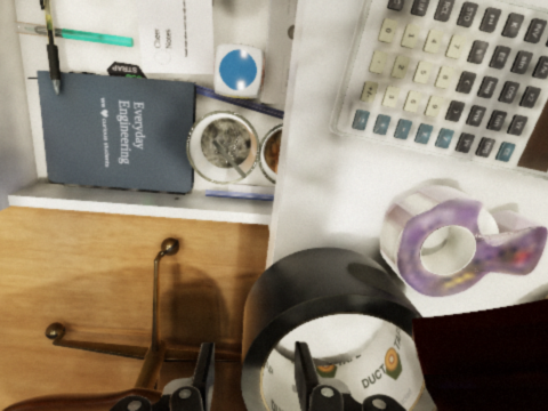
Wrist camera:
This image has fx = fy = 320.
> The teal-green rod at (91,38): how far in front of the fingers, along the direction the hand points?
227 mm
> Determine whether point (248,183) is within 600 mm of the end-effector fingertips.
yes
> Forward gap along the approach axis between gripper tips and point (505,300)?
27 mm
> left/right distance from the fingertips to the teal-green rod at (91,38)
left by 182 mm
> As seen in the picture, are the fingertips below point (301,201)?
yes
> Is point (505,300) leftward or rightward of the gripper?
right
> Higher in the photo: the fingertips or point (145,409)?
the fingertips
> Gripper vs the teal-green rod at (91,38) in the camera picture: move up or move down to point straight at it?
up
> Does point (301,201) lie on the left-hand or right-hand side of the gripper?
right
